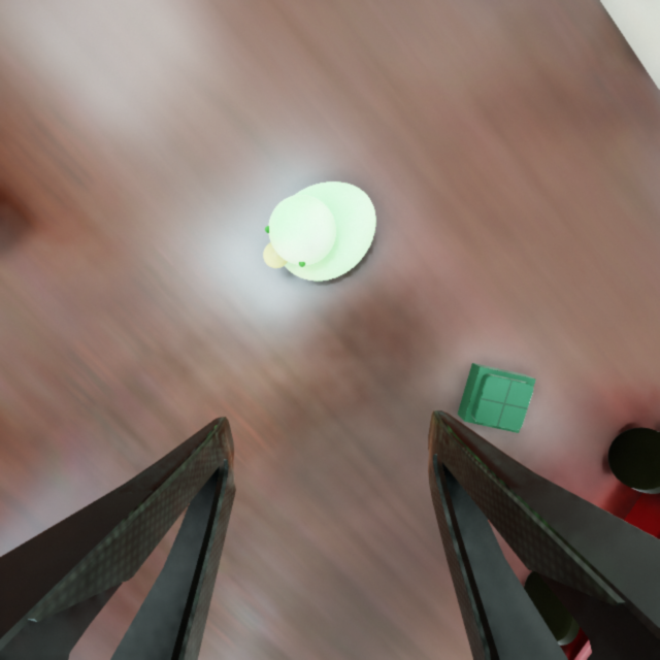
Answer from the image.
| camera-to-surface at (x=110, y=264) distance (meters) | 0.17 |
| depth reading for the surface at (x=274, y=520) (meters) | 0.19 |
| the green toy block seen at (x=500, y=397) range from camera (meters) | 0.17 |
| the surface at (x=385, y=524) behind the green toy duck seen at (x=304, y=232) (depth) (meters) | 0.07 |
| the surface at (x=441, y=168) camera distance (meters) | 0.16 |
